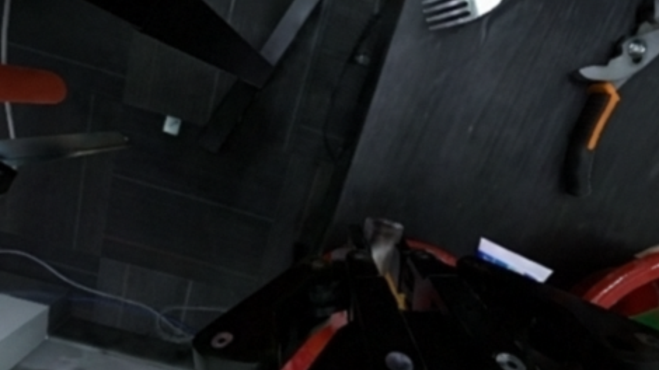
How far forward along the gripper's pointing direction does the pliers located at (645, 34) sit relative to the gripper's fingertips (cm)?
Answer: Estimated 6.8 centimeters.
What lateral offset do the fingertips have to make up to be aligned with the pliers (cm)?
Answer: Around 20.7 centimeters right.
wrist cam says up or down from the tool axis for the pliers?
Answer: Up, in its own frame.
